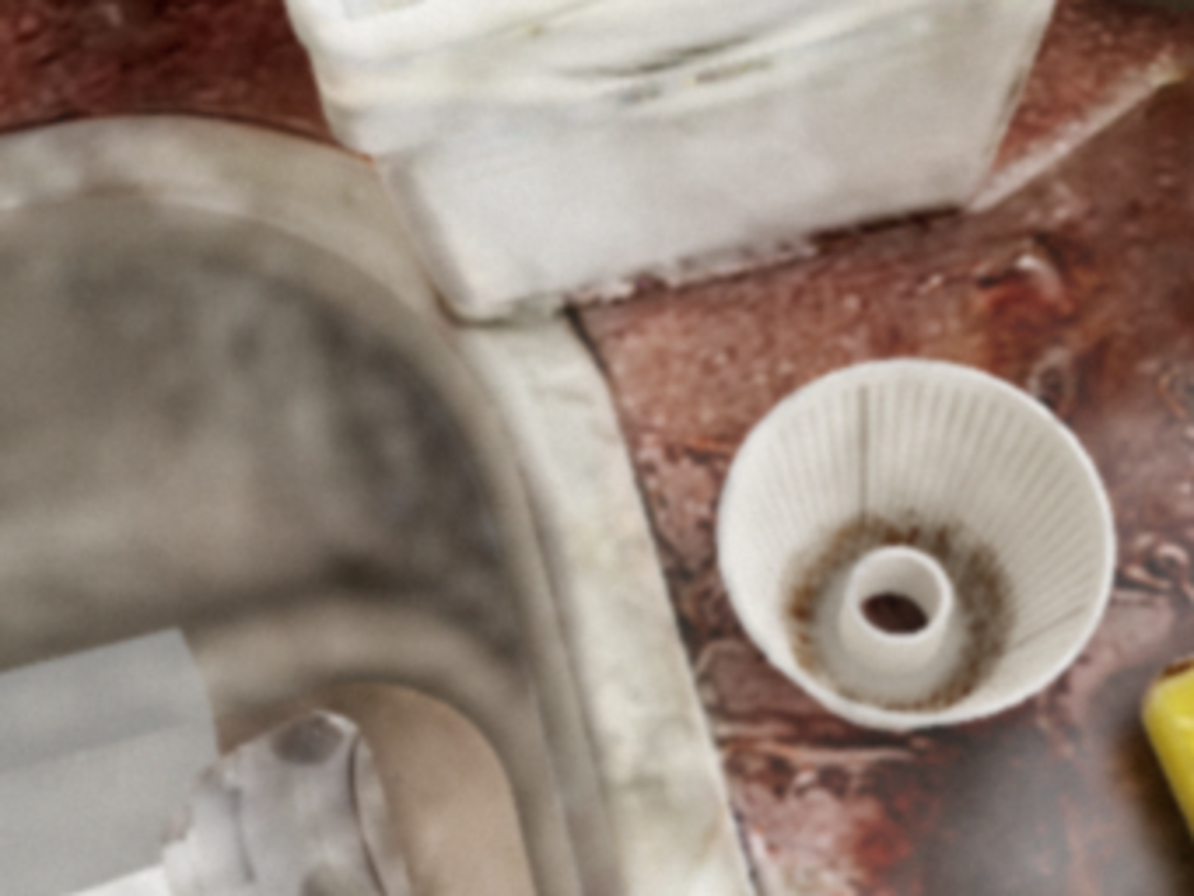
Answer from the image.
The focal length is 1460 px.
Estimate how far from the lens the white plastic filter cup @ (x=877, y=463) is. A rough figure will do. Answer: about 26 centimetres
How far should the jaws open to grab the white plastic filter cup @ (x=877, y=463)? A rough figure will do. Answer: about 6 centimetres
